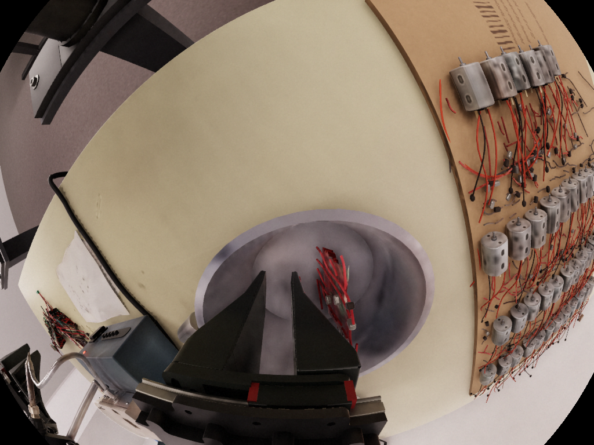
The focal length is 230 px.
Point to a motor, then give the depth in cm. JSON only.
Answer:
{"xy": [554, 192], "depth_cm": 11.5}

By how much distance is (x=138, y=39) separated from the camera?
0.140 meters

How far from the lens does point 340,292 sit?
5.08 inches

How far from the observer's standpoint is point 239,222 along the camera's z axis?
14.9 centimetres

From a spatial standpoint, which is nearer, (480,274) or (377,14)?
(377,14)

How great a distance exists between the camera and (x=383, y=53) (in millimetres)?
111

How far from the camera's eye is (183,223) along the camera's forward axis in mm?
151

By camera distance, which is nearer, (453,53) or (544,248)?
(453,53)

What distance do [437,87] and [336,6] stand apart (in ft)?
0.278

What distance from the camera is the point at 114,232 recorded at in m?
0.157

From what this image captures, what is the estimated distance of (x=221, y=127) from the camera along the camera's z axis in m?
0.131

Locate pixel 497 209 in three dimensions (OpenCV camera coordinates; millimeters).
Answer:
(149, -10, 124)

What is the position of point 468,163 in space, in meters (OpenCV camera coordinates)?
(0.117, -0.040, 0.122)

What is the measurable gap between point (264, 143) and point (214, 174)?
0.038 m

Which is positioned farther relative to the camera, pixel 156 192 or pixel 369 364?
pixel 156 192

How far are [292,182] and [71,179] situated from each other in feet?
0.712

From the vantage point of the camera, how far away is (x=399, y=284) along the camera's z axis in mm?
124

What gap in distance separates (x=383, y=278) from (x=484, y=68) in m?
0.162
